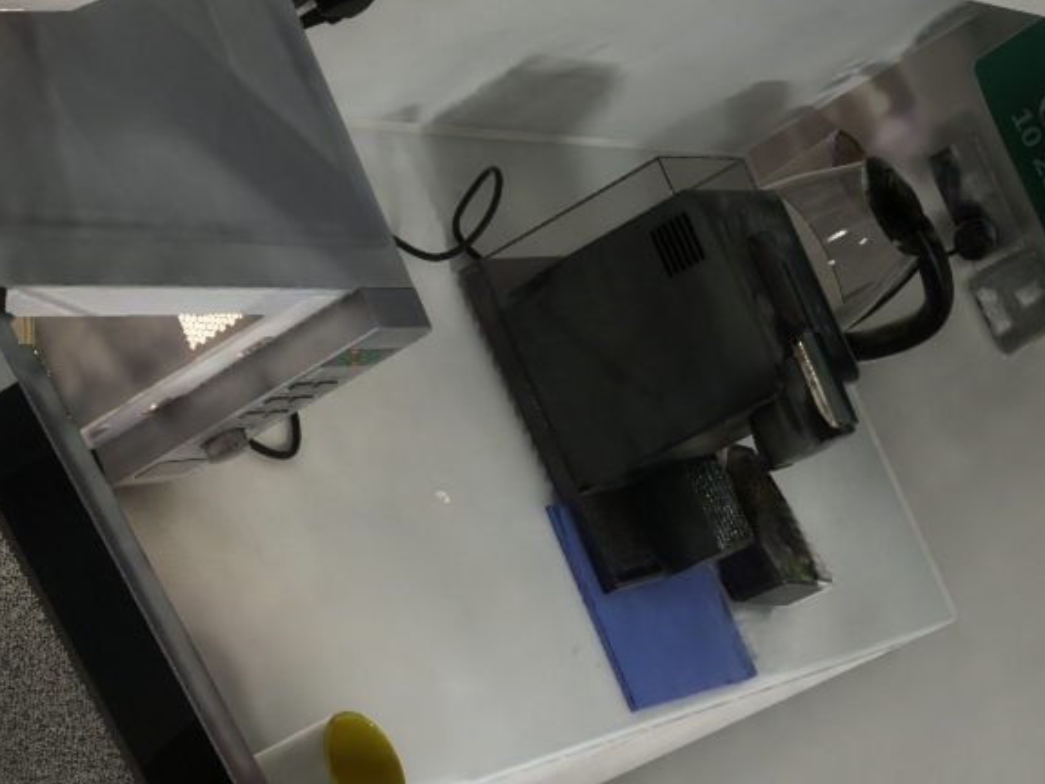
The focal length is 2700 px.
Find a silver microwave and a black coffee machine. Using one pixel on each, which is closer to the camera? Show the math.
Silver microwave: pixel (268, 277), depth: about 162.6 cm
Black coffee machine: pixel (629, 430), depth: about 229.6 cm
Compare the depths: 162.6 < 229.6
Answer: silver microwave
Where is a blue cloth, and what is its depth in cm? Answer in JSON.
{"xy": [691, 639], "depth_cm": 243.1}
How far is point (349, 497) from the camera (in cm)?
208.1
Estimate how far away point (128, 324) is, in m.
1.736
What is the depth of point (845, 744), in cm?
305.2
